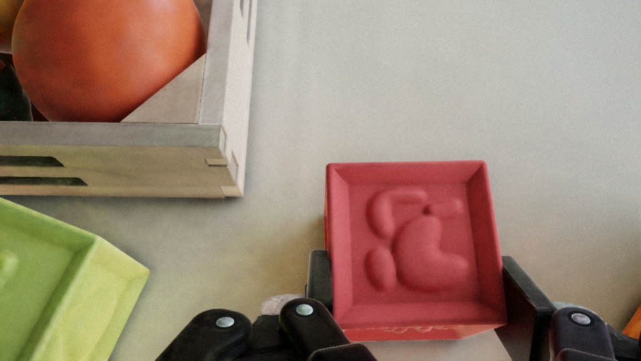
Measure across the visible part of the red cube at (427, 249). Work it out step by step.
True size: about 5.4 cm
Edges: (328, 252), (500, 248)
Size in pixels = sqrt((500 - 328)^2 + (252 - 248)^2) = 172 px
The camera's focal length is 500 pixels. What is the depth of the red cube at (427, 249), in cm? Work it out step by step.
Distance = focal length * true size / size in pixels = 500 * 5.4 / 172 = 15.7 cm
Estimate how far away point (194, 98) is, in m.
0.175
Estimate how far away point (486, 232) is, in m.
0.159
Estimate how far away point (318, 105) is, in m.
0.236
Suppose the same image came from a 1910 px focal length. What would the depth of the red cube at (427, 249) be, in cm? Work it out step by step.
Distance = focal length * true size / size in pixels = 1910 * 5.4 / 172 = 60.0 cm
